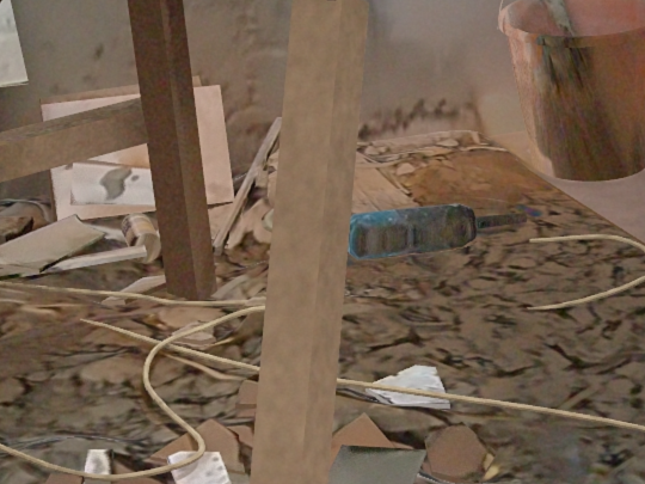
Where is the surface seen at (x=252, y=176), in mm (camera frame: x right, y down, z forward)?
(-94, -88, 2495)

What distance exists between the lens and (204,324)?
6.952 ft

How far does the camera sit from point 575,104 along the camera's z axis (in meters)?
2.480

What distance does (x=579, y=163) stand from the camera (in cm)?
252.7

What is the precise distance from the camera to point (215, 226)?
7.970 ft

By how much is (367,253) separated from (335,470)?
62.7 cm

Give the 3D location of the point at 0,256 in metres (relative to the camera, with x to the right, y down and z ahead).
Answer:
(-0.406, 0.018, 2.334)

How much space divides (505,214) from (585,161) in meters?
0.228

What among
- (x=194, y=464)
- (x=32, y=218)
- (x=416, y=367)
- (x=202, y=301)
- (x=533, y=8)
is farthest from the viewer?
(x=533, y=8)

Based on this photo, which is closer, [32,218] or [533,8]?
[32,218]

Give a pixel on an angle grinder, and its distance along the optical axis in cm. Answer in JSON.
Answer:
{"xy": [424, 222], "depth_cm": 230.7}

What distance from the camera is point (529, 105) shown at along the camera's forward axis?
2533mm

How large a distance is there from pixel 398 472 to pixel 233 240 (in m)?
0.753

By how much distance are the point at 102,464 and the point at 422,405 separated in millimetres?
350

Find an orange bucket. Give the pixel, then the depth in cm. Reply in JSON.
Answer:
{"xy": [569, 81], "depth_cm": 246.5}

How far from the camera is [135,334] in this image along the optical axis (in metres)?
2.136

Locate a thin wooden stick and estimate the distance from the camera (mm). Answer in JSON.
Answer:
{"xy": [265, 152], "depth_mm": 2536}

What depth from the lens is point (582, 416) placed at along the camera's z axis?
6.268 feet

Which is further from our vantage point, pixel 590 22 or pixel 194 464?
pixel 590 22

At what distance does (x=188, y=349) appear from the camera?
2.075m

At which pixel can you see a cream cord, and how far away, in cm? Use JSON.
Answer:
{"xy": [88, 476], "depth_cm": 179.5}
